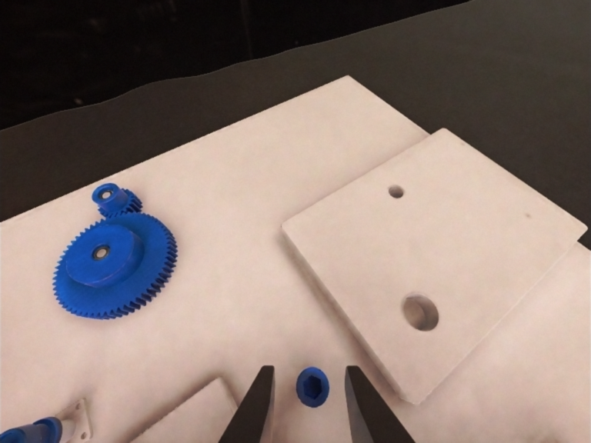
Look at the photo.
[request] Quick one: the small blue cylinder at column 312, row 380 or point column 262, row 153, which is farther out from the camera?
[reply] point column 262, row 153
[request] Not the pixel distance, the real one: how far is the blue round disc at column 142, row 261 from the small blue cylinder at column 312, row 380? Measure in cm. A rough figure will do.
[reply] 11
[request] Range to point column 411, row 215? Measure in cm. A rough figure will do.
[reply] 14
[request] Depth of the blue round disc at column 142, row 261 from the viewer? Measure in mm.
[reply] 133
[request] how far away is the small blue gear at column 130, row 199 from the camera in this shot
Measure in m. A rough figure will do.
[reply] 0.15
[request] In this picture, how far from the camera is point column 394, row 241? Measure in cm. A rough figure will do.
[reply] 14
